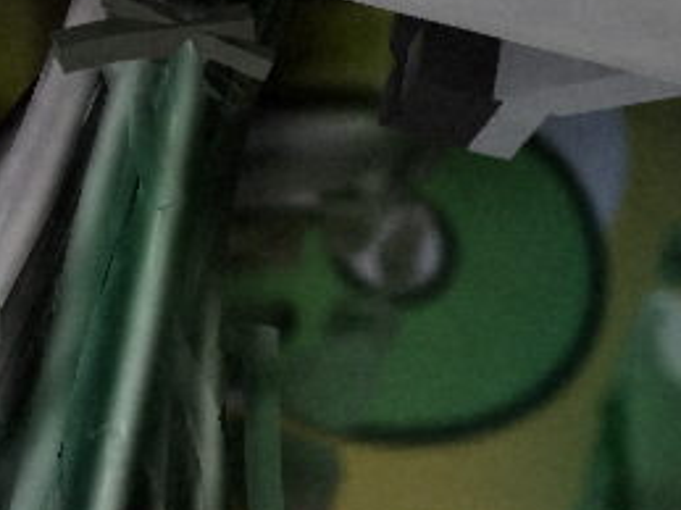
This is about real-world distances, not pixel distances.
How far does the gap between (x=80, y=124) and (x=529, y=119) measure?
0.153 ft

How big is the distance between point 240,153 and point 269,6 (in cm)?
1.7

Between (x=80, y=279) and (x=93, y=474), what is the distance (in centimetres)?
2.0

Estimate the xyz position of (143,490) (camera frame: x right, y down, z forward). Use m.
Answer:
(-0.020, 0.024, 0.308)

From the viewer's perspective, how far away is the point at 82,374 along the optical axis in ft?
1.028

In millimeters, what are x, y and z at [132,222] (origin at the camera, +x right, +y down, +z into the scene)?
(-21, -3, 315)

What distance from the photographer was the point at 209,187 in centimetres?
32.4

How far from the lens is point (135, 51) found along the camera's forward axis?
0.319 meters

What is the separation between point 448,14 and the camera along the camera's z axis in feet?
0.913

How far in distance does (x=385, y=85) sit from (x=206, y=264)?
0.028m

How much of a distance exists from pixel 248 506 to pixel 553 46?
2.63 inches

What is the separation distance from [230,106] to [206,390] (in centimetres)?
3.2

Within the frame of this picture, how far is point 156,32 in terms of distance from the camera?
31.9cm

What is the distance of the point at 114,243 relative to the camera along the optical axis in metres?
0.316

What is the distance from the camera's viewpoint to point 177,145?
0.317m

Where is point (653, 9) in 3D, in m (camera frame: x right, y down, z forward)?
(0.027, -0.022, 0.271)

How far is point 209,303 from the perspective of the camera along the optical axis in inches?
12.58

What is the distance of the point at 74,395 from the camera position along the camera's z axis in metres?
0.313
